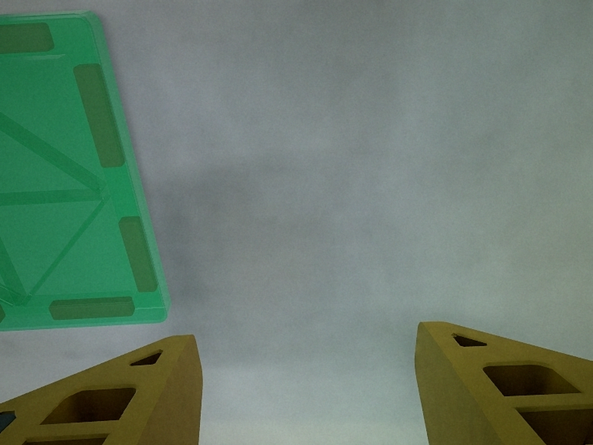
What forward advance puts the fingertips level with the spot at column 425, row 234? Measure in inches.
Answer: 1.1 in
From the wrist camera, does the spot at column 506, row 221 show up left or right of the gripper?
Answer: Right
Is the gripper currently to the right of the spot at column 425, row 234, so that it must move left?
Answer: No
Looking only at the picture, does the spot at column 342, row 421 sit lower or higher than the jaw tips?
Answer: Lower
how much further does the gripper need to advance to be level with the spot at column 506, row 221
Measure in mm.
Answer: 27 mm
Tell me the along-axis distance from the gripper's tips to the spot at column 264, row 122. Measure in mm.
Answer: 27 mm
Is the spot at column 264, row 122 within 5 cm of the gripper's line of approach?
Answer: Yes
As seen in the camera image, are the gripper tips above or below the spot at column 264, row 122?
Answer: Below
